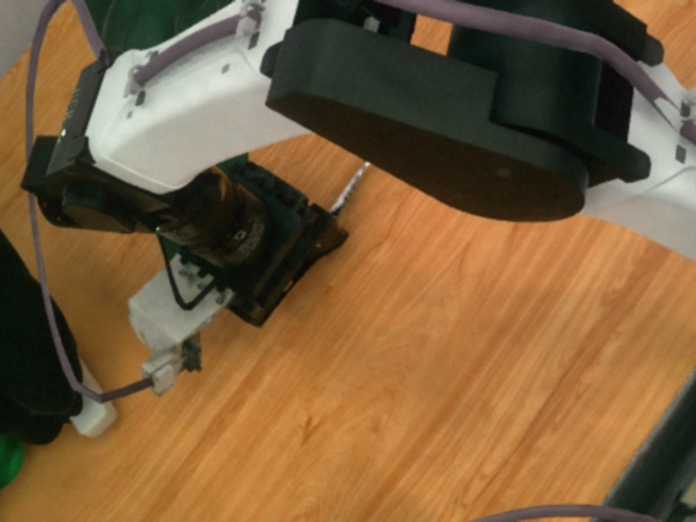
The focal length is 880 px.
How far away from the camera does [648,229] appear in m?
0.391

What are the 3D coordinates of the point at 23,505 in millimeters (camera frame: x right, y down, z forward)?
(-266, 201, 724)

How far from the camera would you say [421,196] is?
0.713 meters

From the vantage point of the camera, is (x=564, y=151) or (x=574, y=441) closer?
(x=564, y=151)

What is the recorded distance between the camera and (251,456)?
680mm

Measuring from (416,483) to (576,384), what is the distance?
0.135 meters

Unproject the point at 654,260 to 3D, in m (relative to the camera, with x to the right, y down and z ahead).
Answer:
(0.225, -0.001, 0.638)

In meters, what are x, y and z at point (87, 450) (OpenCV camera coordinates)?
(-0.214, 0.156, 0.724)

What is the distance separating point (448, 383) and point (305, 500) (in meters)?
0.139

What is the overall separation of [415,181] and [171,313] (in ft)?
1.081

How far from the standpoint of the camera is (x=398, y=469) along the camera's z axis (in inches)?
25.27

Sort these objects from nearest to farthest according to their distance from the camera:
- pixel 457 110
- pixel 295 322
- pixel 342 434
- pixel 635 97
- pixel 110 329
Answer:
pixel 457 110 < pixel 635 97 < pixel 342 434 < pixel 295 322 < pixel 110 329

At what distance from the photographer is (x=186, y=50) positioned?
368 mm

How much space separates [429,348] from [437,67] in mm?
390

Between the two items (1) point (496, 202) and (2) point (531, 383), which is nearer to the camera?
(1) point (496, 202)

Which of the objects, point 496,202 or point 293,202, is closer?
point 496,202

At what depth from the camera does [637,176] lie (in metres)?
0.329

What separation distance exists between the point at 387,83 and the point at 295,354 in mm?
429

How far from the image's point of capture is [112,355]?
0.748 metres

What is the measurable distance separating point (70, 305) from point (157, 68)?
0.440 meters

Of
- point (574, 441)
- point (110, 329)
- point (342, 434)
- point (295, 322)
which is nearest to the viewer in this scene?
point (574, 441)

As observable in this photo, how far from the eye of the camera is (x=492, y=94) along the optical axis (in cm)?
30.4

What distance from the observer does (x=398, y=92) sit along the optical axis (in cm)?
29.5
